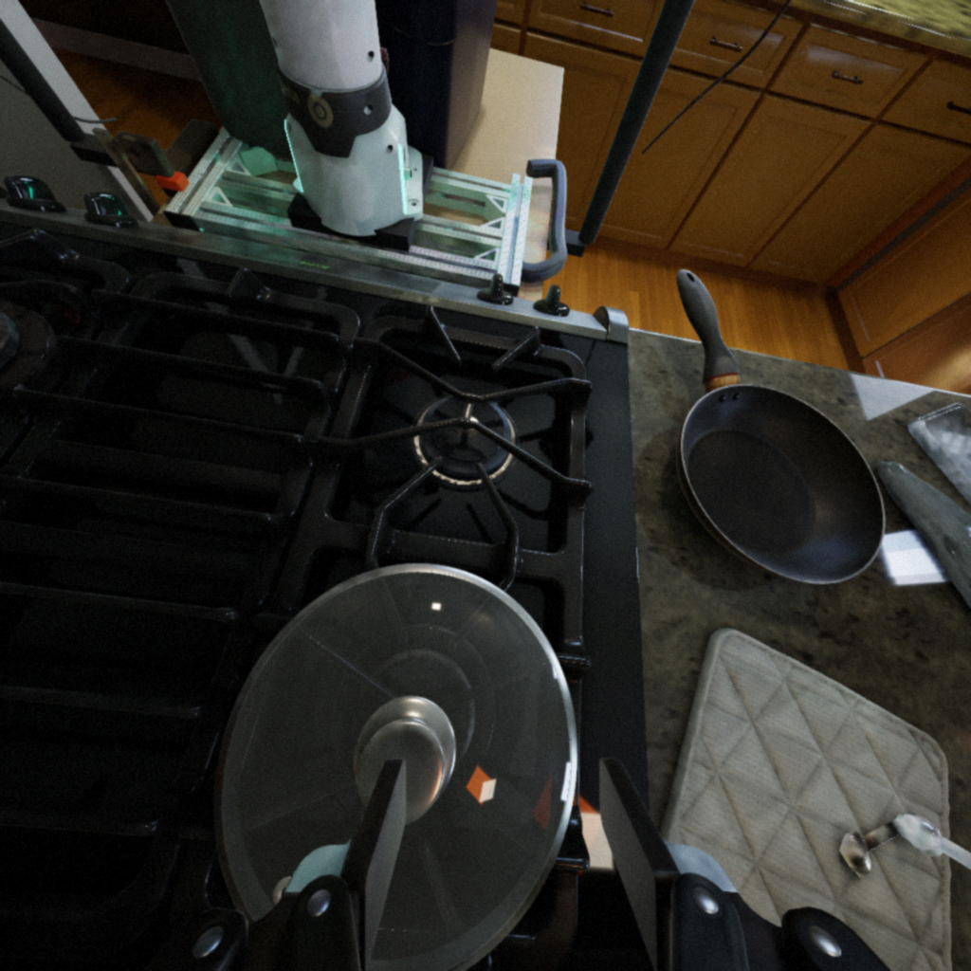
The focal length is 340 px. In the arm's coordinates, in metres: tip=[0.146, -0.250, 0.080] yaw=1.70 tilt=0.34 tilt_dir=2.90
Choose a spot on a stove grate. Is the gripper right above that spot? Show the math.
Stove grate: at (26, 933)
Going straight down, the gripper lands at: (480, 718)
Error right in the picture ≈ -0.222 m
Error up in the picture ≈ -0.097 m
Picture right, in the arm's axes = (cos(yaw), sin(yaw)) = (cos(1.70), sin(1.70)) = (-0.129, 0.992)
Picture up, in the arm's axes = (-sin(yaw), cos(yaw)) = (-0.992, -0.129)
Move = error right * picture right + error up * picture up = -0.222 * (-0.129, 0.992) + (-0.097) * (-0.992, -0.129) = (0.125, -0.208) m
Goal = tip + move = (0.146, -0.250) + (0.125, -0.208) = (0.271, -0.458) m
Distance to move = sqrt(0.125^2 + (-0.208)^2) = 0.243 m
Lined up (within 0.02 m)? 0.243 >= 0.02, so no
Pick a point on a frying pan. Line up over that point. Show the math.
Frying pan: at (735, 473)
Going straight down, the gripper lands at: (480, 718)
Error right in the picture ≈ 0.278 m
Error up in the picture ≈ 0.190 m
Picture right, in the arm's axes = (cos(yaw), sin(yaw)) = (cos(1.70), sin(1.70)) = (-0.129, 0.992)
Picture up, in the arm's axes = (-sin(yaw), cos(yaw)) = (-0.992, -0.129)
Move = error right * picture right + error up * picture up = 0.278 * (-0.129, 0.992) + 0.190 * (-0.992, -0.129) = (-0.224, 0.251) m
Goal = tip + move = (0.146, -0.250) + (-0.224, 0.251) = (-0.078, 0.001) m
Distance to move = sqrt((-0.224)^2 + 0.251^2) = 0.336 m
Lined up before moving (within 0.02 m)? 0.336 >= 0.02, so no
